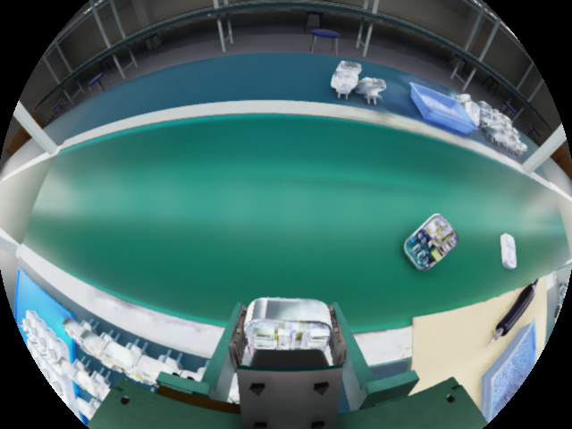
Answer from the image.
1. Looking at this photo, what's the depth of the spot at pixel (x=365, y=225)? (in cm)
29.7 cm
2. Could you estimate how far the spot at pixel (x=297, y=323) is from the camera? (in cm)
11.1 cm
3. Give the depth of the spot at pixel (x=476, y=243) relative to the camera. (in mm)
279 mm
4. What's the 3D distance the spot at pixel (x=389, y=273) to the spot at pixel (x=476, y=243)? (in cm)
24.3 cm
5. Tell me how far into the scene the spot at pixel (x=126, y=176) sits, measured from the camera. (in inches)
13.5 in
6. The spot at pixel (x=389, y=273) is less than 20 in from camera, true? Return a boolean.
true
